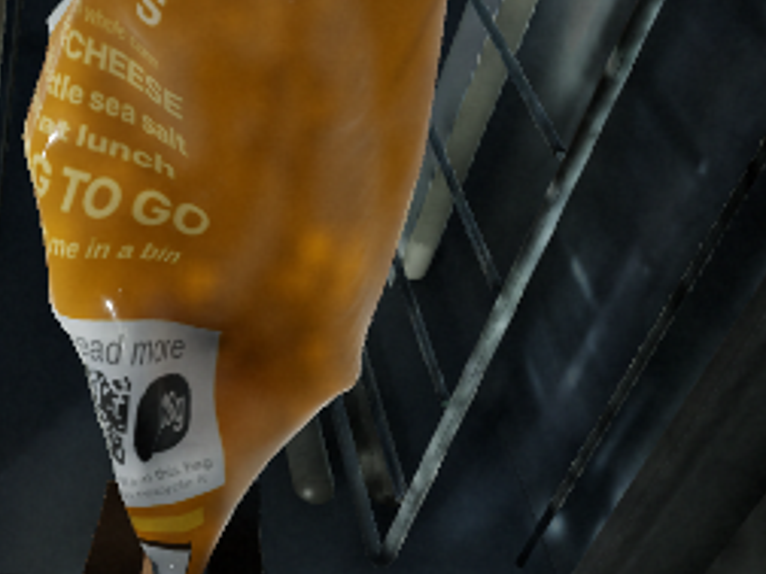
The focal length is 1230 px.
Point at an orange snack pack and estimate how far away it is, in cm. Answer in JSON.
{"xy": [272, 4], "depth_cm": 10.6}
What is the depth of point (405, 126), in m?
0.128
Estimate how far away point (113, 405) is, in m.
0.130
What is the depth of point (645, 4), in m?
0.170
